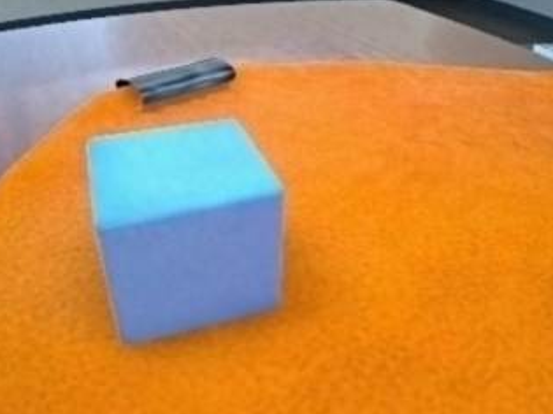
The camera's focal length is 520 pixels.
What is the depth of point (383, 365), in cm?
8.1
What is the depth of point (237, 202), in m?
0.078
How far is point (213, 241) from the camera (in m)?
0.079
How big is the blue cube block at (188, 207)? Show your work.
Actual size ≈ 3.7 cm
Endpoints: (176, 126), (207, 326)
Apparent size = √((207 − 176)² + (326 − 126)²) = 202 px
